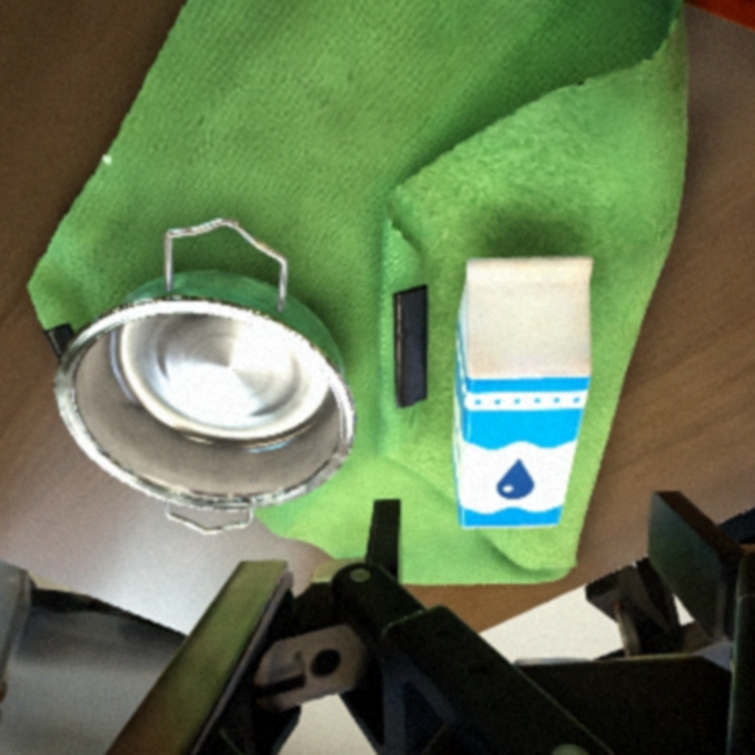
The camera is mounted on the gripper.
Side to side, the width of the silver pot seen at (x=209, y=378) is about 10 cm.
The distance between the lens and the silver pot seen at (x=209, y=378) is 23 cm.
